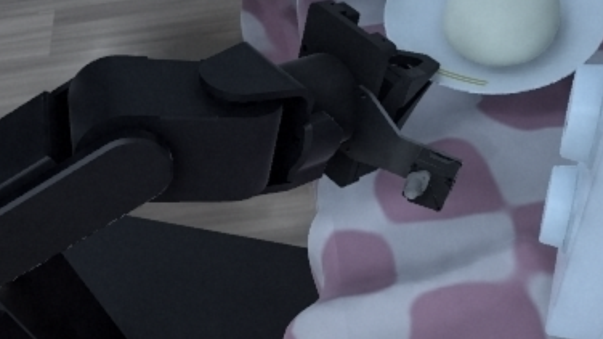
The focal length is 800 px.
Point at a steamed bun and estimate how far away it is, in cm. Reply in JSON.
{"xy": [523, 23], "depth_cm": 54.0}
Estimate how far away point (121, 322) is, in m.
1.17
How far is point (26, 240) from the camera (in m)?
0.42
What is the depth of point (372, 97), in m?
0.47
